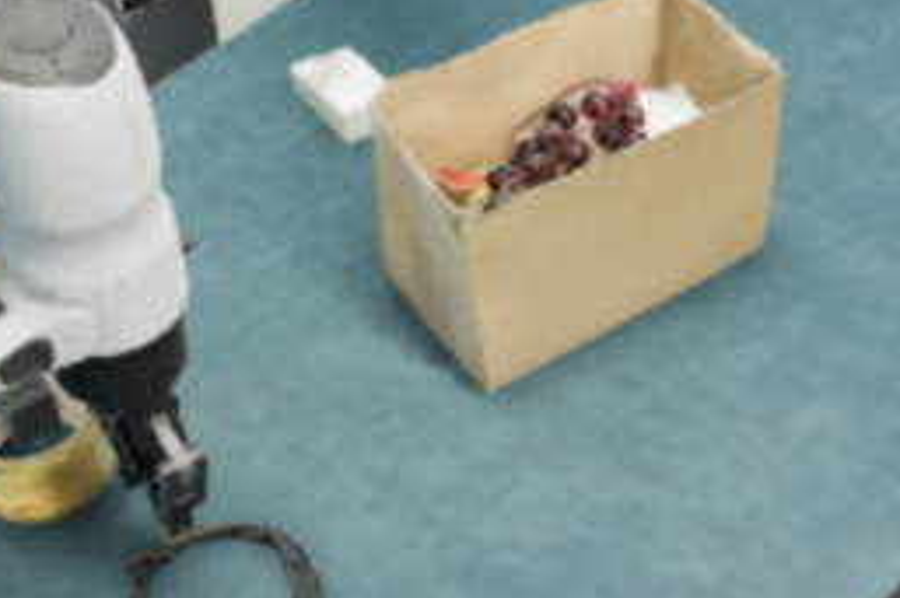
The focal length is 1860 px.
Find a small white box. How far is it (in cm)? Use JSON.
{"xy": [351, 82], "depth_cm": 140.3}
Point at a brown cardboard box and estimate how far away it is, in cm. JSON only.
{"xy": [478, 302], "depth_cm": 115.1}
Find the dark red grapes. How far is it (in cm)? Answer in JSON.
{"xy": [565, 148], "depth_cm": 117.5}
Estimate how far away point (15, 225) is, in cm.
90.1
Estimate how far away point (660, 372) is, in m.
1.207
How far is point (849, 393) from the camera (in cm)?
118.1
